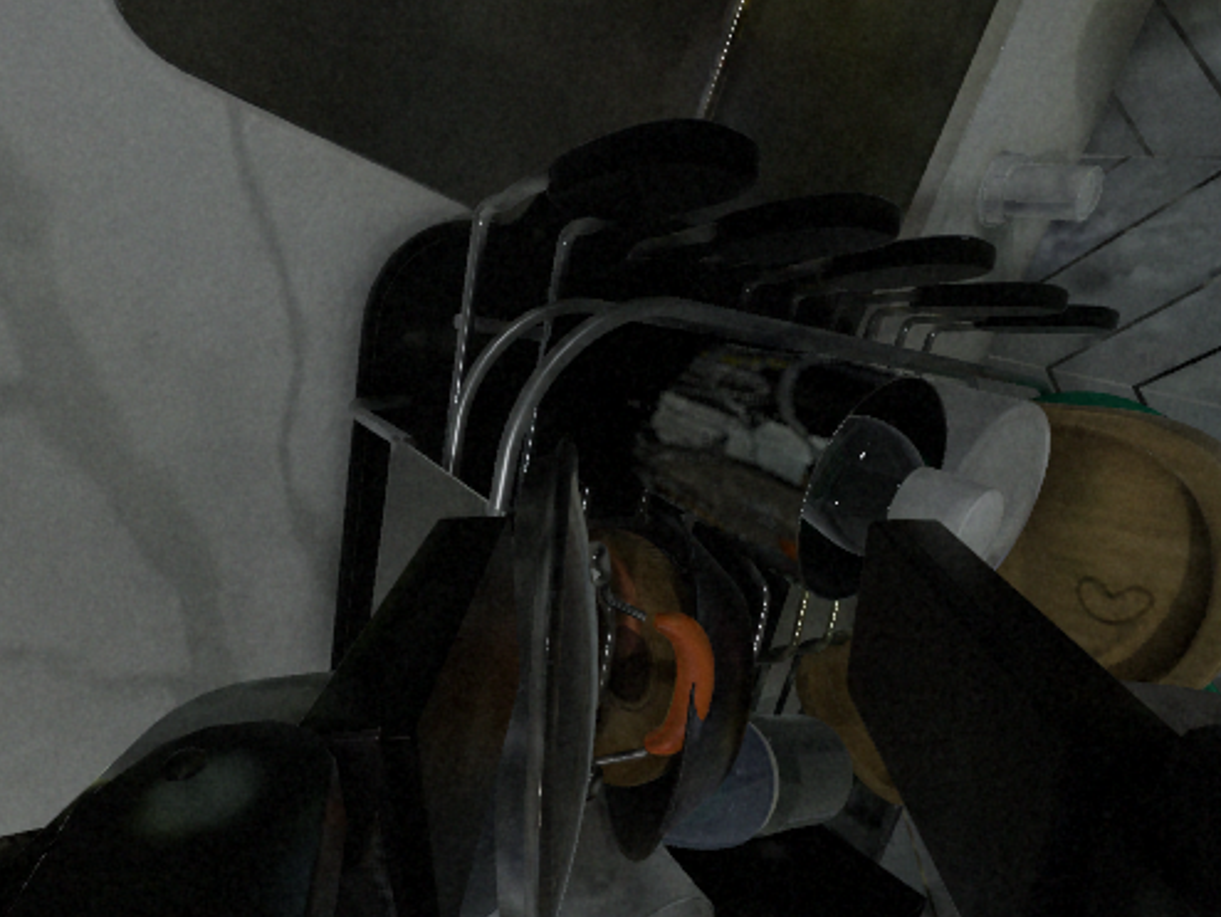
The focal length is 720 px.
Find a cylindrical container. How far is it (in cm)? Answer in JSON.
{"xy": [819, 755], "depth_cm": 38.1}
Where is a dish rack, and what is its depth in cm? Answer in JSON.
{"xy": [448, 292], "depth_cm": 26.6}
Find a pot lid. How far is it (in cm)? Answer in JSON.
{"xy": [549, 792], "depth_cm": 14.8}
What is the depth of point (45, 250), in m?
0.198
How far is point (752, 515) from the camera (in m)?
0.199
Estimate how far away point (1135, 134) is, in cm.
49.2
